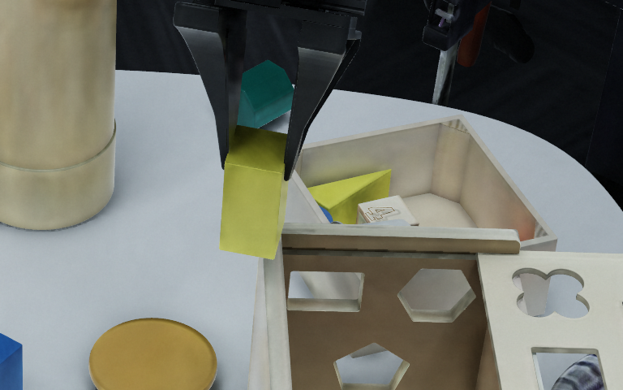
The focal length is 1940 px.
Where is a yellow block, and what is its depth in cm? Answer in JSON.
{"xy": [241, 223], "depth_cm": 96.6}
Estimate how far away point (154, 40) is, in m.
2.63
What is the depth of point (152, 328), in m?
1.15
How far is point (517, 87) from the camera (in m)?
2.62
